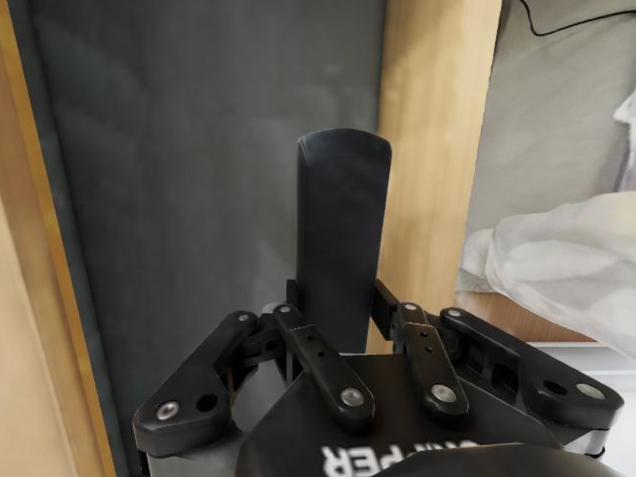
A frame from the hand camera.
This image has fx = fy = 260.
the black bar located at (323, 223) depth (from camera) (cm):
13.4
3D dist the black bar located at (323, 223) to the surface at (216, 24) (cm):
30.6
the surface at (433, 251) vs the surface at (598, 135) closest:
surface at (433, 251)
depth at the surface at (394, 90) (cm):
28.2
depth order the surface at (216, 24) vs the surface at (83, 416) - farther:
surface at (216, 24)
